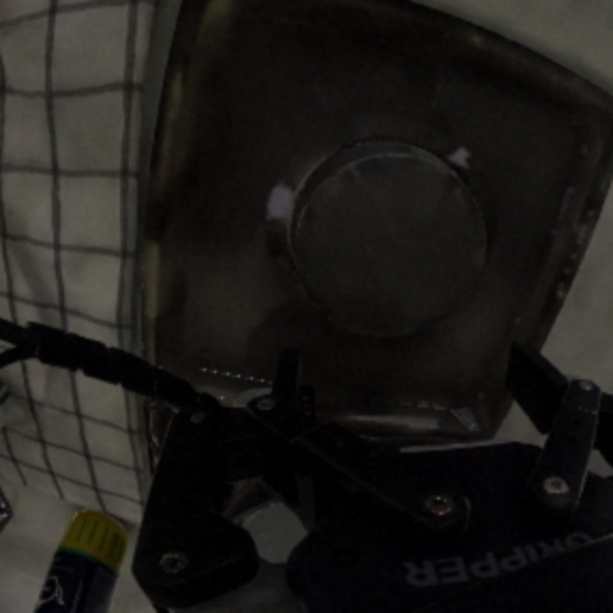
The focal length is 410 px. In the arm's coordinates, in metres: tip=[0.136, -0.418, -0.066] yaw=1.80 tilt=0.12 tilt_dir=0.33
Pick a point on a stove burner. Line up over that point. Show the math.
Stove burner: pixel (378, 247)
Going straight down, the gripper lands at: (393, 324)
Gap right in the picture ≈ -0.009 m
Gap up in the picture ≈ 0.038 m
Picture right, in the arm's axes = (cos(yaw), sin(yaw)) = (cos(1.80), sin(1.80)) = (-0.227, 0.974)
Picture up, in the arm's axes = (-sin(yaw), cos(yaw)) = (-0.974, -0.227)
Move = gap right · picture right + gap up · picture up = -0.009 · (-0.227, 0.974) + 0.038 · (-0.974, -0.227) = (-0.035, -0.017) m
New position = tip + move = (0.136, -0.418) + (-0.035, -0.017) = (0.101, -0.435) m
Distance to move = √((-0.035)² + (-0.017)²) = 0.039 m
Lined up before the move (within 0.02 m)? 0.039 ≥ 0.02, so no
